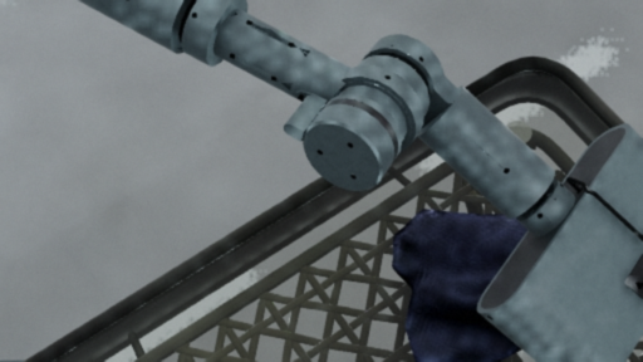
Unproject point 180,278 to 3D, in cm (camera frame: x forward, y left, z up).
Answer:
(79.2, 12.4, -8.6)

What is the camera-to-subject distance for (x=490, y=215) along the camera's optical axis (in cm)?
76.4

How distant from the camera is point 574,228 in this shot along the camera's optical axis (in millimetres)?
549

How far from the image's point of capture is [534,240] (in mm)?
570

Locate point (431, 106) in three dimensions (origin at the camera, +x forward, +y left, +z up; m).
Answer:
(0.552, -0.067, 0.046)

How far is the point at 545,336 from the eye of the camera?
53.7 centimetres

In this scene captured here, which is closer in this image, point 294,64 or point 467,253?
point 294,64

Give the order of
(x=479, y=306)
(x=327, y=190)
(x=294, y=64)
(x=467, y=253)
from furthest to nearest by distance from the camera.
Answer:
(x=327, y=190) > (x=467, y=253) > (x=479, y=306) > (x=294, y=64)

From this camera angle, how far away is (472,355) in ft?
2.371

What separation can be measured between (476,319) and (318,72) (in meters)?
0.296

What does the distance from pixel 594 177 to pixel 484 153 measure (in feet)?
0.249

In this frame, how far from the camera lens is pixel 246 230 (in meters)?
0.802

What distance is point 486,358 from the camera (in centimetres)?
71.8

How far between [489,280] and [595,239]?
17.6 cm

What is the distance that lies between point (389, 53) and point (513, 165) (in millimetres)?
103

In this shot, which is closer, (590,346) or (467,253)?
(590,346)

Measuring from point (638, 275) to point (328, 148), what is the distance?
0.693 feet

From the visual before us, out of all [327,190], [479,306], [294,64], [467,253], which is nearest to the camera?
[294,64]

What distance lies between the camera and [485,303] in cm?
56.1

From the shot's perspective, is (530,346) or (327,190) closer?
(530,346)

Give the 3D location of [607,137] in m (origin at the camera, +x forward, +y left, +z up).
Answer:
(0.598, -0.190, 0.029)

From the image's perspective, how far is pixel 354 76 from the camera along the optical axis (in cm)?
51.9

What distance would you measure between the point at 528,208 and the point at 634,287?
0.267 feet
